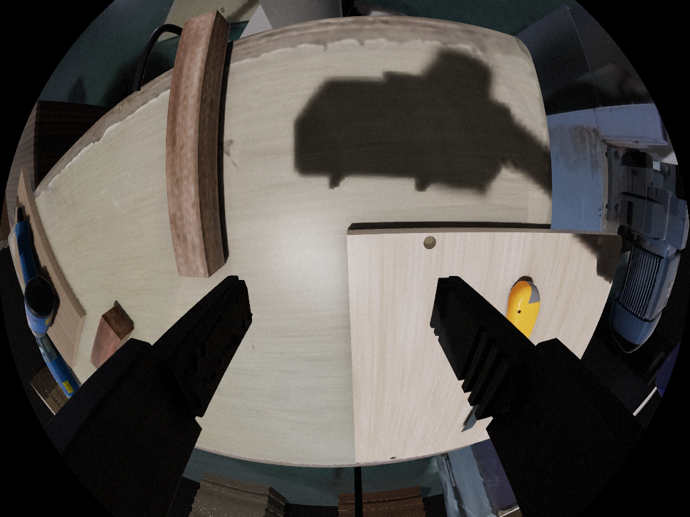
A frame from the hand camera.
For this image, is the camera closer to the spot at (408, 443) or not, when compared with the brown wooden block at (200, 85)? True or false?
false
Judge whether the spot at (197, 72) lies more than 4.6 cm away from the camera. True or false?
true
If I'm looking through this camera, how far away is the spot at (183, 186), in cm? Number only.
13.3
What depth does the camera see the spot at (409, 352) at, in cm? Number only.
19.1
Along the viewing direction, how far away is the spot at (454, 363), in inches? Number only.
1.9
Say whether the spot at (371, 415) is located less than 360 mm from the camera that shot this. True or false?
true
